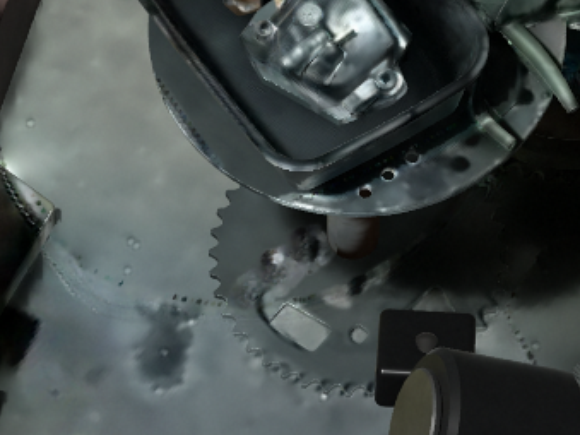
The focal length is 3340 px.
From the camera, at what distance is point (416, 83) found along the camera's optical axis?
5.015 ft

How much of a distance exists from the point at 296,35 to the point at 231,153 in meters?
0.068

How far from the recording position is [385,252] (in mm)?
1783

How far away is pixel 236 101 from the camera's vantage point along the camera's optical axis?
5.007 feet

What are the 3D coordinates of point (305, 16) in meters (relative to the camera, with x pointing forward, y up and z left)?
(1.501, 0.091, -0.007)

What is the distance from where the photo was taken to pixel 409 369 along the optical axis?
1417 millimetres

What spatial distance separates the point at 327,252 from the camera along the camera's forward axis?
178.3 centimetres

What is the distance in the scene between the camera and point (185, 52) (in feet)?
4.922

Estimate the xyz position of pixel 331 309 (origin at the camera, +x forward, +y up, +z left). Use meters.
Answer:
(1.770, -0.049, -0.022)

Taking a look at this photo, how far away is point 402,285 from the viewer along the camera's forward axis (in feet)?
5.824

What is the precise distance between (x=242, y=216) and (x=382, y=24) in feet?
0.922

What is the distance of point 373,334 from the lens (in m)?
1.764

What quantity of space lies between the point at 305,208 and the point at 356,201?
0.93 inches
